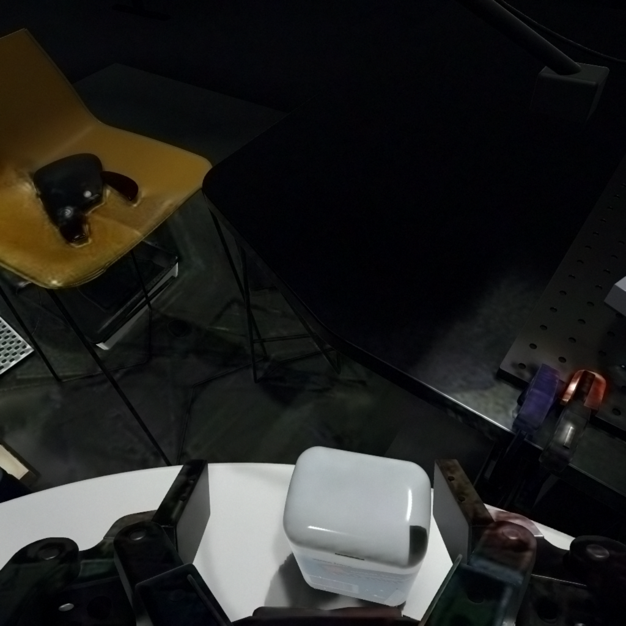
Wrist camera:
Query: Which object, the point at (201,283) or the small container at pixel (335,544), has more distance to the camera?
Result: the point at (201,283)
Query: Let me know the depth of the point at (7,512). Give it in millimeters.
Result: 296 millimeters
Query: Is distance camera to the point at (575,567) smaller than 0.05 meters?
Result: no
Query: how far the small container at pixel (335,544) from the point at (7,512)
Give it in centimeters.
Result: 23.5 centimeters
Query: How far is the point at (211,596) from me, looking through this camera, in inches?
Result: 3.6 inches
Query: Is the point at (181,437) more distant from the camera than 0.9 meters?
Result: yes
